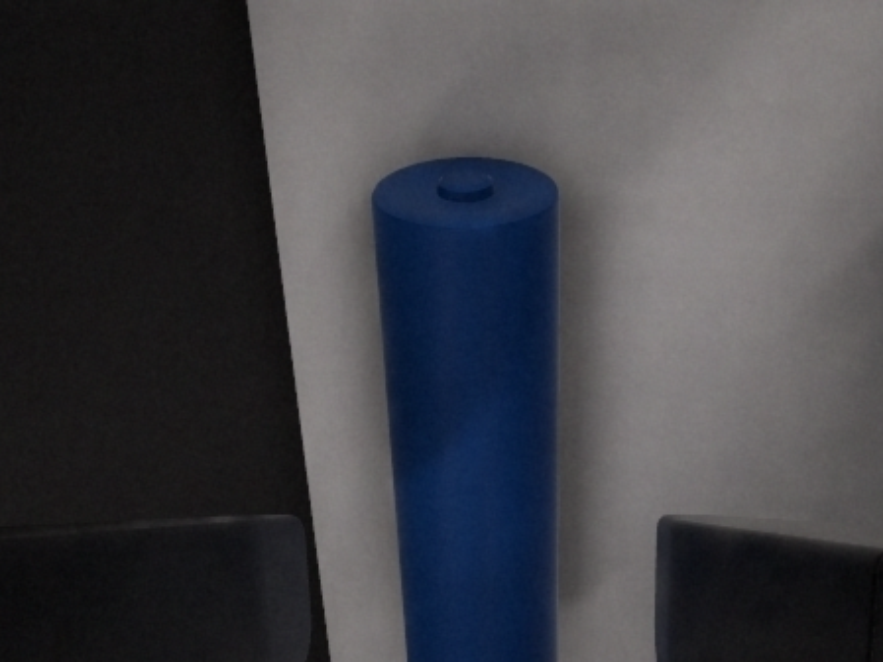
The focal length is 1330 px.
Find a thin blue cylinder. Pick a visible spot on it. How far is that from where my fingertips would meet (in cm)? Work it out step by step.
Where the fingertips would meet: pixel (482, 564), depth ≈ 10.3 cm
Thin blue cylinder: pixel (455, 234), depth ≈ 9.8 cm
Ahead = object depth - fingertip depth = 9.8 - 10.3 = -0.5 cm
Right of the fingertips ≈ -0.2 cm
Down from the fingertips ≈ -2.5 cm
Straight-line distance = sqrt(ahead^2 + right^2 + down^2) = sqrt((-0.5)^2 + (-0.2)^2 + (-2.5)^2) = 2.6 cm
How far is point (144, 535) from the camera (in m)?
0.070
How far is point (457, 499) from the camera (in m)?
0.111
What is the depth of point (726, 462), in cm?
12.7
